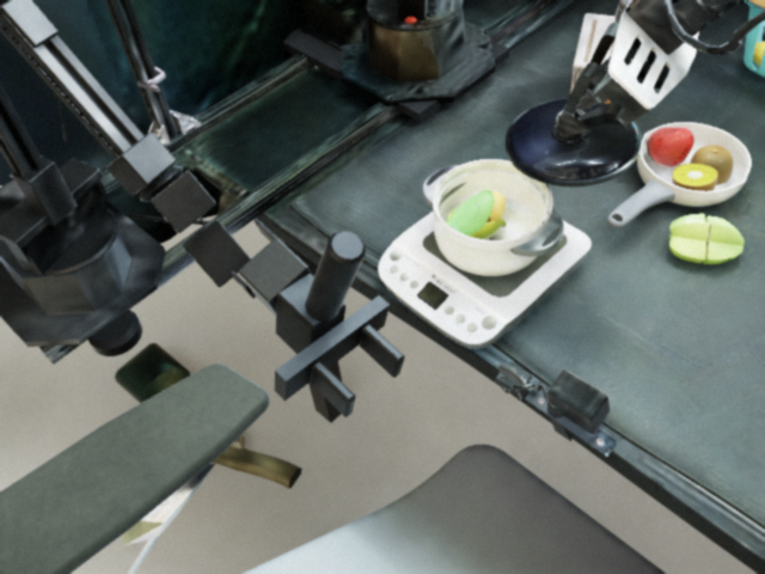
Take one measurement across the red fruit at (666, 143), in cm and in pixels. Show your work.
True span ≈ 4.0 cm
Opposite edges: (655, 131), (679, 156)
Span in pixels = √((679 - 655)² + (156 - 131)²) = 35 px
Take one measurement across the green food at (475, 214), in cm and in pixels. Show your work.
True span ≈ 3.1 cm
Opposite edges: (463, 202), (485, 223)
Span in pixels = √((485 - 463)² + (223 - 202)²) = 30 px
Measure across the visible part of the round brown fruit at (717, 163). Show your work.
True span ≈ 4.5 cm
Opposite edges: (699, 148), (731, 175)
Span in pixels = √((731 - 699)² + (175 - 148)²) = 42 px
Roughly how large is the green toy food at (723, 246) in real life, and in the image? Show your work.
True span ≈ 4.3 cm
Opposite edges: (723, 263), (725, 221)
Span in pixels = √((725 - 723)² + (263 - 221)²) = 42 px
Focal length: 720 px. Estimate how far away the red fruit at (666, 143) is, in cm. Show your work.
Distance = focal length × true span / span in pixels = 720 × 4.0 / 35 = 82.3 cm
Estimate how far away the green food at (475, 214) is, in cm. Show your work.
Distance = focal length × true span / span in pixels = 720 × 3.1 / 30 = 74.4 cm
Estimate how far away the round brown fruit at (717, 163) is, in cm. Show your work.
Distance = focal length × true span / span in pixels = 720 × 4.5 / 42 = 77.1 cm
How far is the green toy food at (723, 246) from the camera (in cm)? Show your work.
Distance = focal length × true span / span in pixels = 720 × 4.3 / 42 = 73.7 cm
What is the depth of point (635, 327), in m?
0.702
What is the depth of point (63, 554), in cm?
64.0
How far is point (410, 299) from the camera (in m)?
0.714
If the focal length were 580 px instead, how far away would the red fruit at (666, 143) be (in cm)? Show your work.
Distance = focal length × true span / span in pixels = 580 × 4.0 / 35 = 66.3 cm
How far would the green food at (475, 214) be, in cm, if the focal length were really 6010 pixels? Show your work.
Distance = focal length × true span / span in pixels = 6010 × 3.1 / 30 = 621.0 cm
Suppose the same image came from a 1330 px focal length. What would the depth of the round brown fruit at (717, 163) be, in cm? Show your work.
Distance = focal length × true span / span in pixels = 1330 × 4.5 / 42 = 142.5 cm
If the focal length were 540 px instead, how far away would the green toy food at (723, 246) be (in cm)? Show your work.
Distance = focal length × true span / span in pixels = 540 × 4.3 / 42 = 55.3 cm
